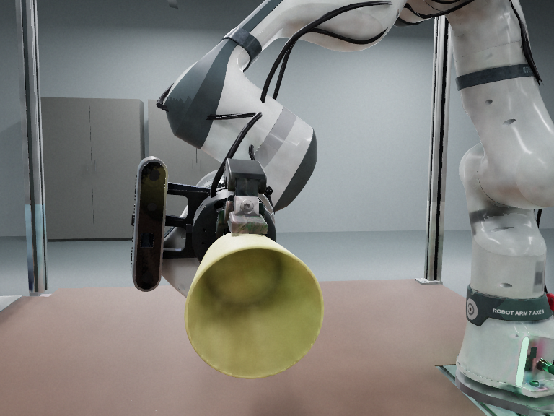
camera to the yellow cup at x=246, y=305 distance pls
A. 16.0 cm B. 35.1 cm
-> B
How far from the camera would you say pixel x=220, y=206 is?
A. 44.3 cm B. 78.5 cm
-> A
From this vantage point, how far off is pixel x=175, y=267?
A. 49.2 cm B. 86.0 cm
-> A
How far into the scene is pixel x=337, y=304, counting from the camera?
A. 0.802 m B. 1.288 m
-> B
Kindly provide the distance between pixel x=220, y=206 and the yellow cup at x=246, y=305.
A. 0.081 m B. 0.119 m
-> B
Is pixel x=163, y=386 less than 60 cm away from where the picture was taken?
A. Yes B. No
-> B
